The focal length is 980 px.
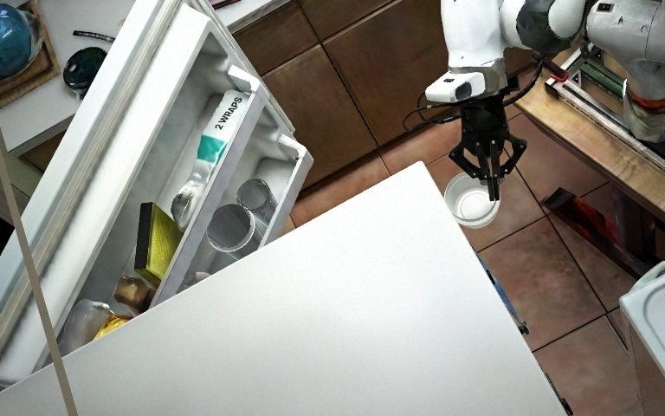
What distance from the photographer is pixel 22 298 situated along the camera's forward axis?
138.3 cm

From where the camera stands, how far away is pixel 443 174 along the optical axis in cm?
308.9

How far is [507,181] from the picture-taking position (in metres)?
3.012

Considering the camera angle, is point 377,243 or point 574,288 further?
point 574,288

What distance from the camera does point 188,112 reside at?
1.663m

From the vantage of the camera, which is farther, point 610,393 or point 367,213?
point 610,393

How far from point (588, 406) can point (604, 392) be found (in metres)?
0.059

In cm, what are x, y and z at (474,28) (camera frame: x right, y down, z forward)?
(21.8, -27.5, 149.5)

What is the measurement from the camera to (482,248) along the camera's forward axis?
9.670ft

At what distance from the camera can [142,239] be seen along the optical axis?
149.6 cm

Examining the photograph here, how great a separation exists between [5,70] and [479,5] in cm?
141.6

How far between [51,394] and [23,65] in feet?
4.617

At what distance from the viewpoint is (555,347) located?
9.055ft

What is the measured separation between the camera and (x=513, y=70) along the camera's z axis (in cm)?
307.8

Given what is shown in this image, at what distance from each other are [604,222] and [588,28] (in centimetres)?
100.4

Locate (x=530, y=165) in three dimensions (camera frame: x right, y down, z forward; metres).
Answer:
(0.610, -0.132, 3.012)

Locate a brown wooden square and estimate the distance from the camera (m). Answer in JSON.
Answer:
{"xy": [45, 75], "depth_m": 2.500}

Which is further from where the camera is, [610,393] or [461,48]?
[610,393]
